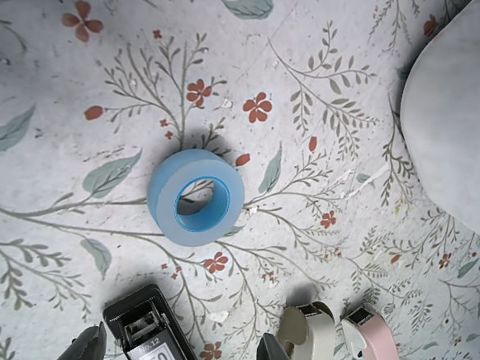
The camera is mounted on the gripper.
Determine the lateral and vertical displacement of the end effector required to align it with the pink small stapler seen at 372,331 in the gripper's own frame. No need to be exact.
5in right, 6in down.
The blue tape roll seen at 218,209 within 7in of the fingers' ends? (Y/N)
Y.
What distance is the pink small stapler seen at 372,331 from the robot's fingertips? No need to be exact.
9in.
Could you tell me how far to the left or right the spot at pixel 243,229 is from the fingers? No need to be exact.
1in right.
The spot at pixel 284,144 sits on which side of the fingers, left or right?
Right.
